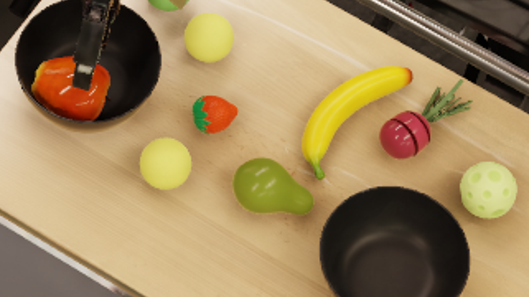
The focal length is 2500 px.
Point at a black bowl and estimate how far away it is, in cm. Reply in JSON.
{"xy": [404, 279], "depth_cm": 284.9}
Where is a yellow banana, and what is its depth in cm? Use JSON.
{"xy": [376, 83], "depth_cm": 293.7}
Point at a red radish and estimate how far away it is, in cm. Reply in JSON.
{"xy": [432, 114], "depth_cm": 292.8}
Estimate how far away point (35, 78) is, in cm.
290.3
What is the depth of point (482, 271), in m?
2.863
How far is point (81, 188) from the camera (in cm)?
289.2
